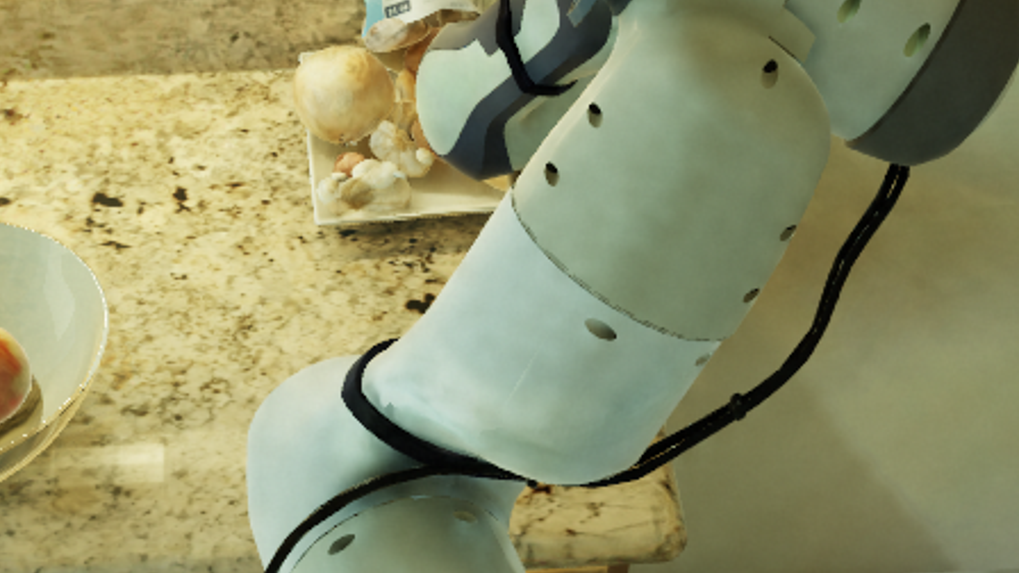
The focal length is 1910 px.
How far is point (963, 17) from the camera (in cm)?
78.9
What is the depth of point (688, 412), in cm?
224.9
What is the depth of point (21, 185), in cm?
174.1
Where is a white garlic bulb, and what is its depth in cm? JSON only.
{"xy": [385, 178], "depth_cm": 166.9}
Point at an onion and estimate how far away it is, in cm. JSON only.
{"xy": [330, 101], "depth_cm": 171.5}
